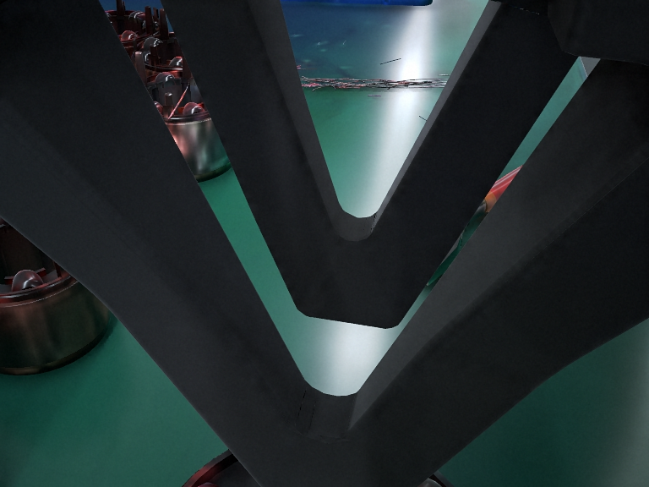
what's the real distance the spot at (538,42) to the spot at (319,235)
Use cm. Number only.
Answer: 3.6
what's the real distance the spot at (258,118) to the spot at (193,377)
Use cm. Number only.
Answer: 3.6
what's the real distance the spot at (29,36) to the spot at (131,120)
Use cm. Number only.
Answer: 1.0
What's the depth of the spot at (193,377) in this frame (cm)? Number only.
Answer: 6.6
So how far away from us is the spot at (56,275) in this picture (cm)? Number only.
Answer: 22.1
